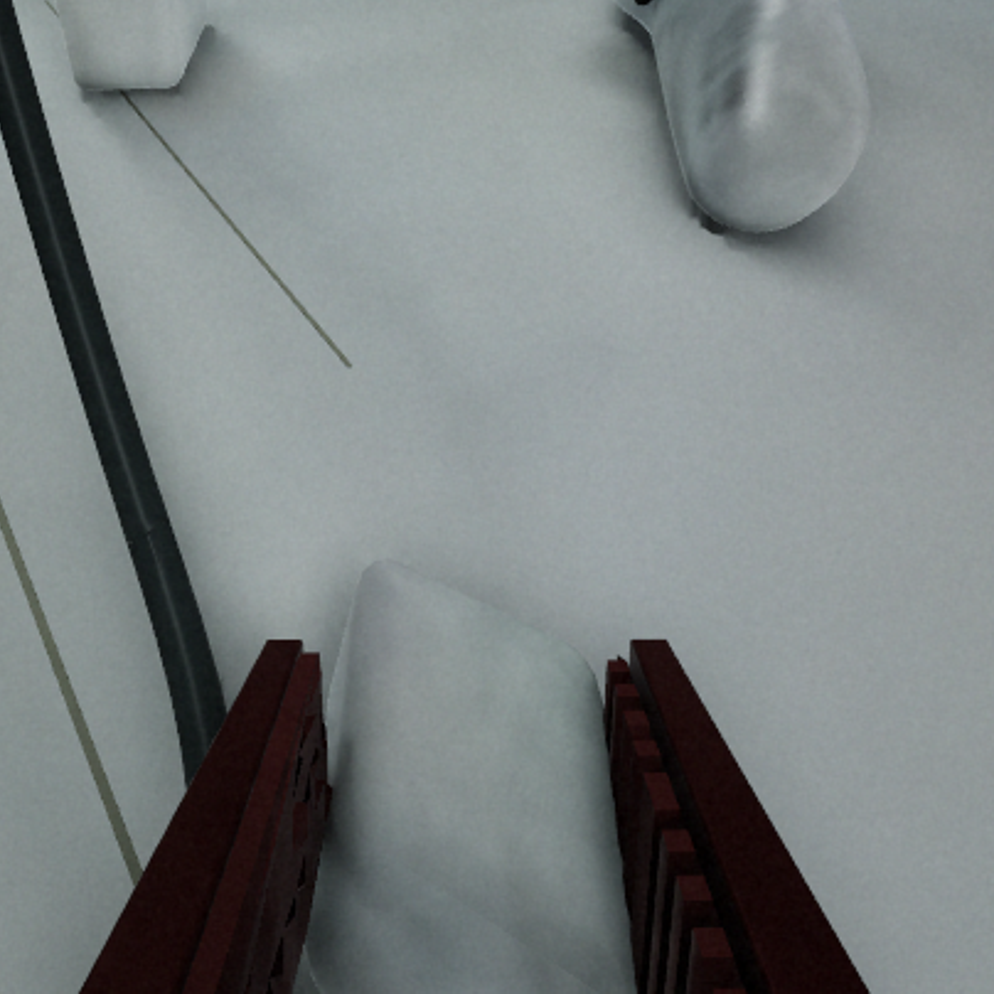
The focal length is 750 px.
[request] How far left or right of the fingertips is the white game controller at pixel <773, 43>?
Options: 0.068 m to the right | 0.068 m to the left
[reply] 0.068 m to the right
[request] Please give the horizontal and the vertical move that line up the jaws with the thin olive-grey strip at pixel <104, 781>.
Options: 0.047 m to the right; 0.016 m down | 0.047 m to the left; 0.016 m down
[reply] 0.047 m to the left; 0.016 m down
